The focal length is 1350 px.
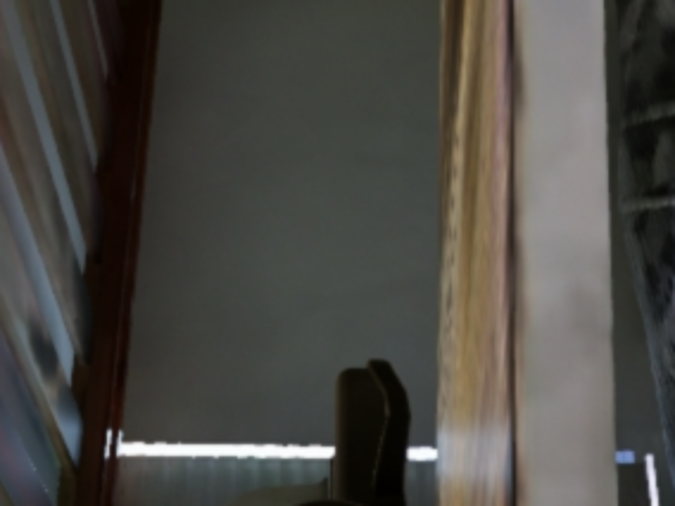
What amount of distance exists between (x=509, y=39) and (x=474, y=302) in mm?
52

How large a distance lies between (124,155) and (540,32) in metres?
1.60

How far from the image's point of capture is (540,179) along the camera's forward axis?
0.615ft

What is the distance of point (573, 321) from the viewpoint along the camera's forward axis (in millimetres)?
182

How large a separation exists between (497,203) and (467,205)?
4.5 cm

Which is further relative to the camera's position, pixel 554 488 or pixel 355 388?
pixel 554 488

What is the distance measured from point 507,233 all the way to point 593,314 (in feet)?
0.05

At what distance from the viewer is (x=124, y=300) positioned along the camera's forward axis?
65.94 inches

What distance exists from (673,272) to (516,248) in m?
1.35

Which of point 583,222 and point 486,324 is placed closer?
point 583,222

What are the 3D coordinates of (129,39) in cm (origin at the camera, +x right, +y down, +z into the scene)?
(-28.7, -29.6, 186.2)

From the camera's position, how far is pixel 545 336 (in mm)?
181

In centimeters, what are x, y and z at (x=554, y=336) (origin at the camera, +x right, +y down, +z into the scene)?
(2.9, 1.1, 18.1)

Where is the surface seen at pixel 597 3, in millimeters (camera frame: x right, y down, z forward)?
(37, -36, 195)

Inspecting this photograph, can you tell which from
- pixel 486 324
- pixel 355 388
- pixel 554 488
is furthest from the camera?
pixel 486 324

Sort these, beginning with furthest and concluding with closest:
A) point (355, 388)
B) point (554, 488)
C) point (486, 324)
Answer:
point (486, 324) → point (554, 488) → point (355, 388)

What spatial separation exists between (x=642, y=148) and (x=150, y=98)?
66.7 centimetres

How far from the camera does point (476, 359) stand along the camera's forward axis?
22.2cm

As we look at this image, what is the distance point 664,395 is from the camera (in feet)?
5.00

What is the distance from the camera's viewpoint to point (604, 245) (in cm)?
18.5

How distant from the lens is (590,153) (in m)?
0.19

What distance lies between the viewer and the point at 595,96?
0.19 metres
